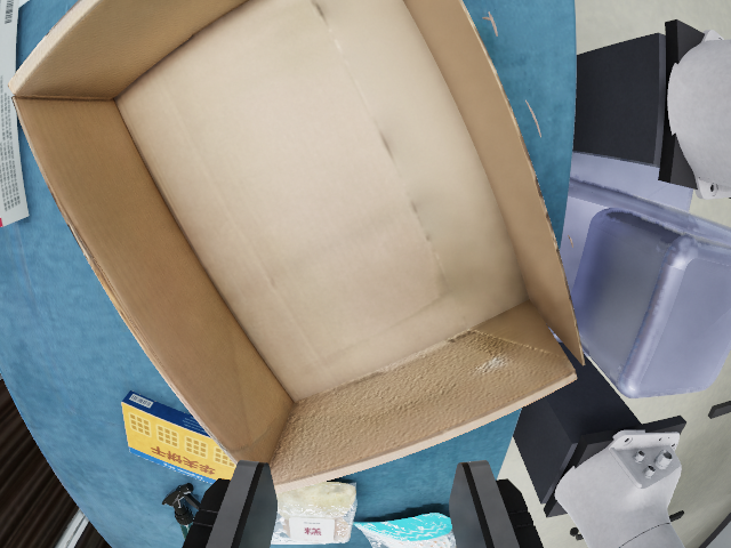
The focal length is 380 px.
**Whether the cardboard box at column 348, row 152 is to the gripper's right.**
No

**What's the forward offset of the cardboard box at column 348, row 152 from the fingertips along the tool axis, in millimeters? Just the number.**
245

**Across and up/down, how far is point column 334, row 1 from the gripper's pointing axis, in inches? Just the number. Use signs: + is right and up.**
(-1.0, 8.1)

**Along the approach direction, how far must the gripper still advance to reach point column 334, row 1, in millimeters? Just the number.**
240

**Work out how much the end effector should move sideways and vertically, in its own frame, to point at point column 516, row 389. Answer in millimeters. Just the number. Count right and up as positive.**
(111, -81)

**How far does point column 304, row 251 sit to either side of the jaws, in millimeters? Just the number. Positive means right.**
-51

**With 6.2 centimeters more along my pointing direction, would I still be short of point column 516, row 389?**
Yes

